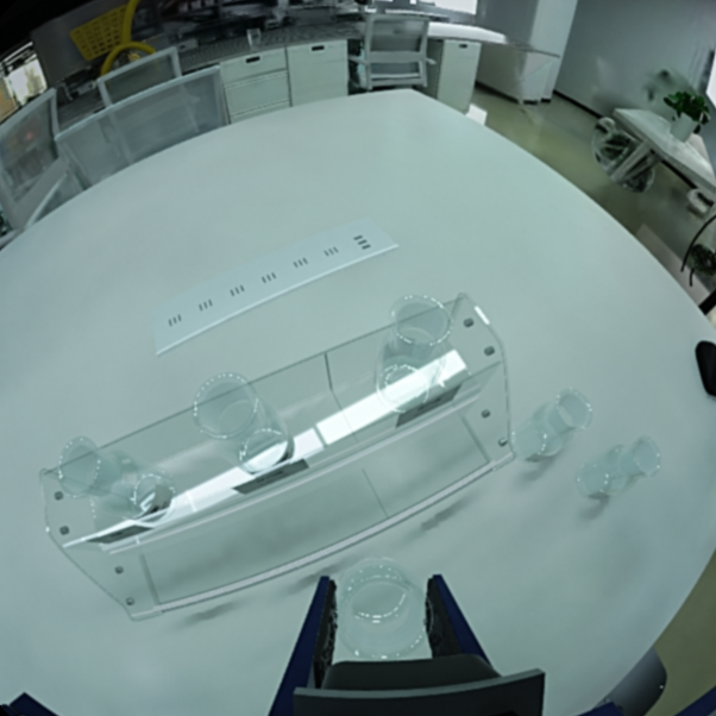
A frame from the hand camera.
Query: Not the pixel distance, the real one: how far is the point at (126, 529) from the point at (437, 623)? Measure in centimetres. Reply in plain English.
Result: The distance from the point at (126, 529) to the point at (437, 623) is 19.2 cm.
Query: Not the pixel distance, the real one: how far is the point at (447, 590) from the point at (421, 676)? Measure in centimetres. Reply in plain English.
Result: The distance from the point at (447, 590) to the point at (421, 676) is 9.0 cm.
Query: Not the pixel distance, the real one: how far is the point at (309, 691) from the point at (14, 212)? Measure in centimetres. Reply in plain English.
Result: The distance from the point at (309, 691) to the point at (14, 212) is 140.5 cm.
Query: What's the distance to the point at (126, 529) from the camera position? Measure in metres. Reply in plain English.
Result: The estimated depth of the point at (126, 529) from the camera is 0.168 m.
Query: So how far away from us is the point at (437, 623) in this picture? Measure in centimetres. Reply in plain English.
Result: Seen from the camera, the point at (437, 623) lies at a depth of 9.2 cm.
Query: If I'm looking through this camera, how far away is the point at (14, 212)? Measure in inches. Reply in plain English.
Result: From where the picture was taken, the point at (14, 212) is about 26.3 in away.
